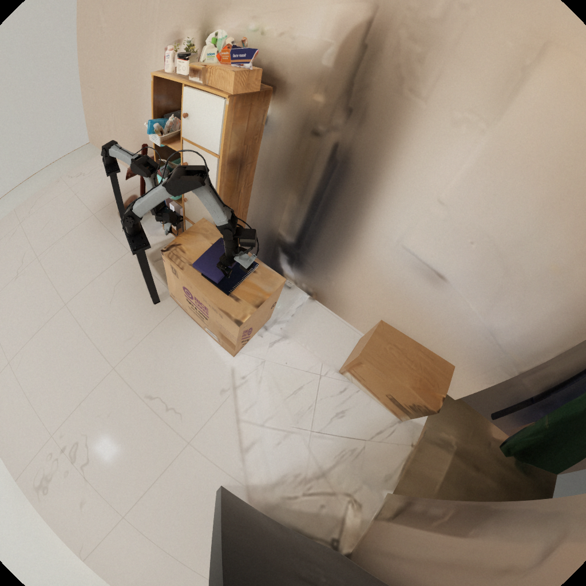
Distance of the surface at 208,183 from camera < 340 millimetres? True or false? False
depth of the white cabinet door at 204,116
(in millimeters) 873 millimetres
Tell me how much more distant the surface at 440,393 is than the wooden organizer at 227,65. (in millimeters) 478 millimetres
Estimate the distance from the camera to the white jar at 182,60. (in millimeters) 753 millimetres
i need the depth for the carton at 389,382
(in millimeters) 1259 millimetres
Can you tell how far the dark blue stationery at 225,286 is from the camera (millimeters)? 1119 millimetres
